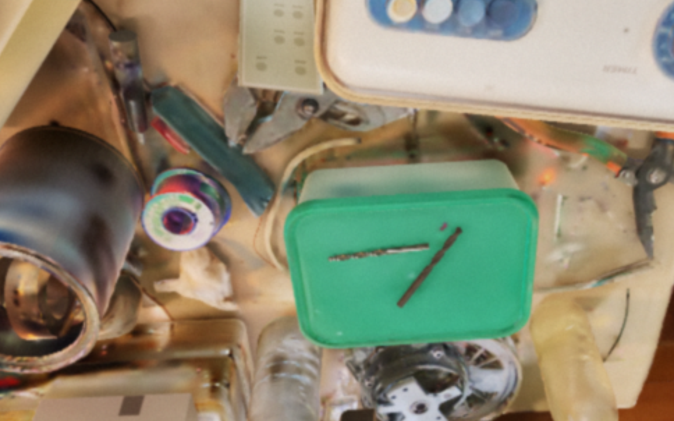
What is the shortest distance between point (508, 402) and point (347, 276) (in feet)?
0.750

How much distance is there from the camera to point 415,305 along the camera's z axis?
53.6cm

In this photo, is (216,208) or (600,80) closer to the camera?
(600,80)

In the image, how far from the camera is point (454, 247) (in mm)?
505

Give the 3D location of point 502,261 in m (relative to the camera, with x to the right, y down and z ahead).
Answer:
(0.115, 0.035, 0.511)

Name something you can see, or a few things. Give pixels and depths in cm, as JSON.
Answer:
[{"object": "green capped bottle", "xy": [566, 332], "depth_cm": 57.8}, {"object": "yellow capped bottle", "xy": [290, 385], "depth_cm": 56.1}]

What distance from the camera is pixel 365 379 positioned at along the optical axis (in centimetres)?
61.1

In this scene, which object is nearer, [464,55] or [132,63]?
[464,55]

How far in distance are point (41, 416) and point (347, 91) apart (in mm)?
311

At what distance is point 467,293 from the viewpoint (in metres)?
0.529

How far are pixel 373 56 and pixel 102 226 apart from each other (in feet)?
0.632

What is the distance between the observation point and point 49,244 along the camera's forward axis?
43.1 centimetres

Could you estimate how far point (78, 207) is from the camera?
46.5 centimetres

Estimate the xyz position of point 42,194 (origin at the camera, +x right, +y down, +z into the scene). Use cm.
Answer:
(-16.8, -0.8, 45.8)

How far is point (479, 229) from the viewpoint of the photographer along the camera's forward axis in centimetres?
49.6

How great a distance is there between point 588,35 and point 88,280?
1.044 feet

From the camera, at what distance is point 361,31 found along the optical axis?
1.420 ft
